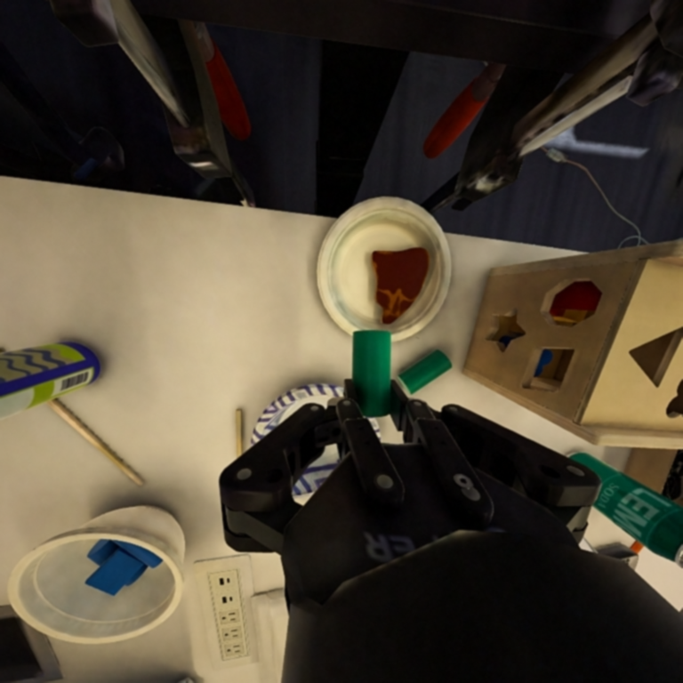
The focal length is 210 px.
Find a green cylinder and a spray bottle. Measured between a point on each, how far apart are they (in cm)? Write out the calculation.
Green cylinder: pixel (365, 373), depth ≈ 14.7 cm
Spray bottle: pixel (80, 365), depth ≈ 20.5 cm
Difference in the image plane ≈ 27.2 cm
Depth difference = 20.5 − 14.7 = 5.8 cm
Total distance = √(difference in the image plane² + depth difference²) = √(27.2² + 5.8²) = 27.8 cm
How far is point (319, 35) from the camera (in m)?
0.088
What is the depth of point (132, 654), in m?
0.321
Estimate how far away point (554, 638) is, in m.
0.023
